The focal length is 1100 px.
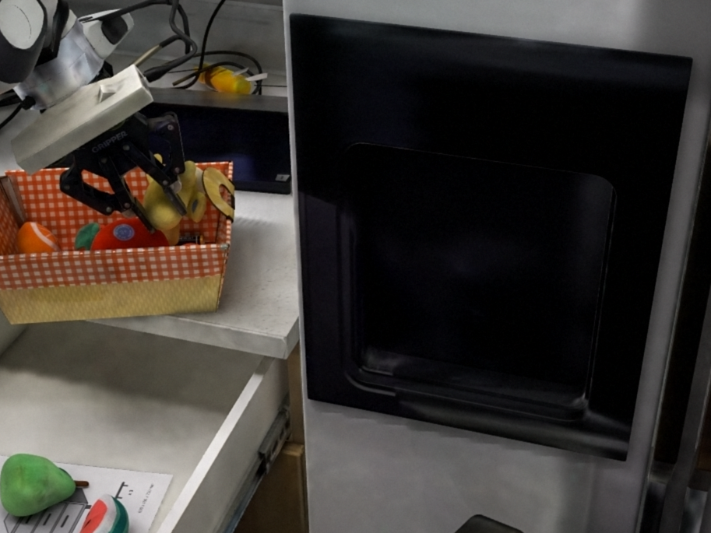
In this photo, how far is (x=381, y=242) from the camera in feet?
2.993

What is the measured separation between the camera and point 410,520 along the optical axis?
3.364 ft

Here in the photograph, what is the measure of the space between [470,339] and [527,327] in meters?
0.052

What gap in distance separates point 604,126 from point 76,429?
781 mm

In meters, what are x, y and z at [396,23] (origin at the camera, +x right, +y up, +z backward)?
(0.029, 0.168, -0.763)

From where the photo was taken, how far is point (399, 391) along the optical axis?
0.941 m

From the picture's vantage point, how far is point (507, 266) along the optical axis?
88.7cm

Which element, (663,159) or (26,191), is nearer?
(663,159)

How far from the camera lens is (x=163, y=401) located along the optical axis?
52.17 inches

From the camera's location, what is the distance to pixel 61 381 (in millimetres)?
1358

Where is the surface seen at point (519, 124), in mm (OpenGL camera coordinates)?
(116, 100, -772)

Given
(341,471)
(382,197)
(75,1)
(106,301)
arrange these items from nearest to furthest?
(382,197) → (341,471) → (106,301) → (75,1)

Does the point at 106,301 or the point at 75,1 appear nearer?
the point at 106,301

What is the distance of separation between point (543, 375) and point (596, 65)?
0.304 metres

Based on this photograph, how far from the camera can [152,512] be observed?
1.176m

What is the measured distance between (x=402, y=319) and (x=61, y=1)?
1.411 ft

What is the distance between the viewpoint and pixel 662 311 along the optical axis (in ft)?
2.694

